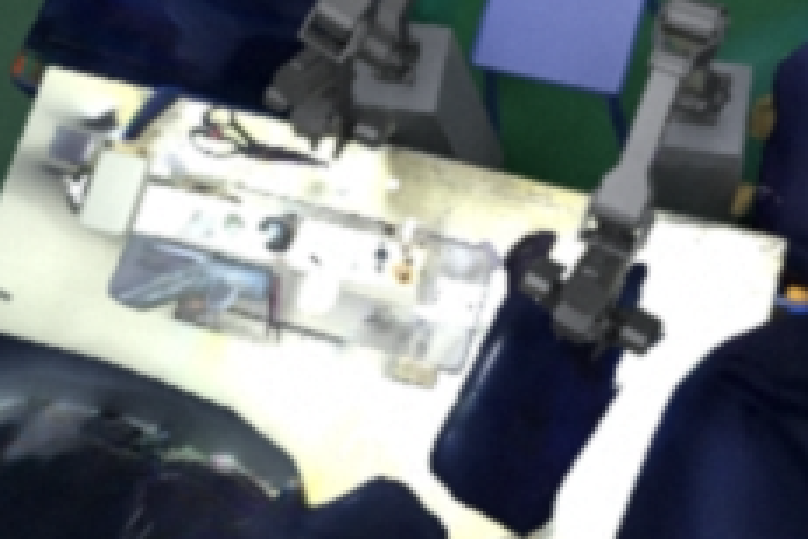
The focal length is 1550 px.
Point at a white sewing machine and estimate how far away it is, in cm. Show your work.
Pixel: (201, 246)
Opposite edges: (77, 218), (447, 303)
Size in pixels = sqrt((447 - 77)**2 + (303 - 218)**2) = 380 px
Actual size ~ 53.8 cm
Distance from the camera = focal length * actual size / size in pixels = 1550 * 53.8 / 380 = 219.4 cm
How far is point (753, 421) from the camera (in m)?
2.115
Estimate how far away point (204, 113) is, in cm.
240.1
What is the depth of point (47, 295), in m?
2.359
